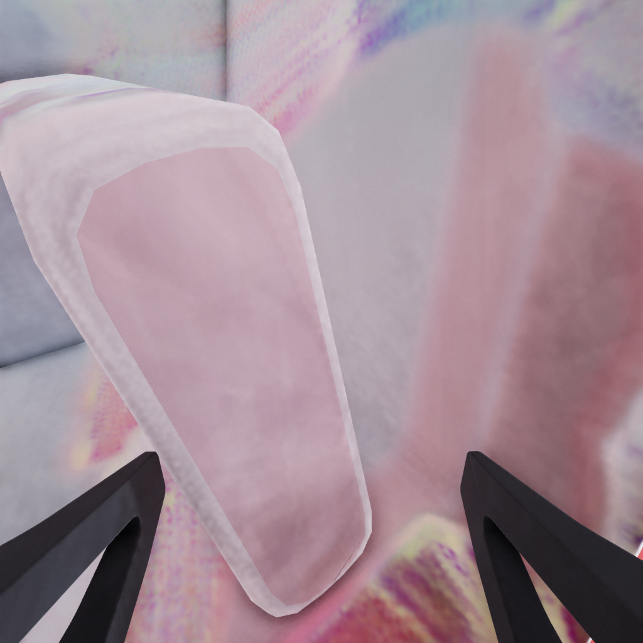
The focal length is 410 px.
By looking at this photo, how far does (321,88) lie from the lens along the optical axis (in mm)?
151

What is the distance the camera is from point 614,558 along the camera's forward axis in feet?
0.20

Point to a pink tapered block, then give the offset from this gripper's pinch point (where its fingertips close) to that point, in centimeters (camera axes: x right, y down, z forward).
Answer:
[146,188], offset (-2.5, -5.8, -4.3)

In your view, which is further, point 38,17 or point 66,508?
point 38,17

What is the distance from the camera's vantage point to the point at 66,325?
20.6 cm

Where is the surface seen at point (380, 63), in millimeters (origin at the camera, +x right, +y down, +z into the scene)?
(18, -81, 129)

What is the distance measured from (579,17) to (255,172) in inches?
3.08

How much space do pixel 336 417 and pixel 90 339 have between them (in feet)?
0.19

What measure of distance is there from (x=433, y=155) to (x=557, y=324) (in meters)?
0.06

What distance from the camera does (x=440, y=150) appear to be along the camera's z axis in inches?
4.73

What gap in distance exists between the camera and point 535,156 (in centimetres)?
10.1

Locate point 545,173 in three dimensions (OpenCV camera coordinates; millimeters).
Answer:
(54, -36, 100)

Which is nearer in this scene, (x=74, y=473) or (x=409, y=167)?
(x=409, y=167)

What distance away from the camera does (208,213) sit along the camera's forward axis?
70 mm

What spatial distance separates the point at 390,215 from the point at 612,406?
0.08 metres

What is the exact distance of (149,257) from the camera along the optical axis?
0.215 ft

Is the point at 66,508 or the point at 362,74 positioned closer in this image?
the point at 66,508

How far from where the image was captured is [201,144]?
0.219 ft
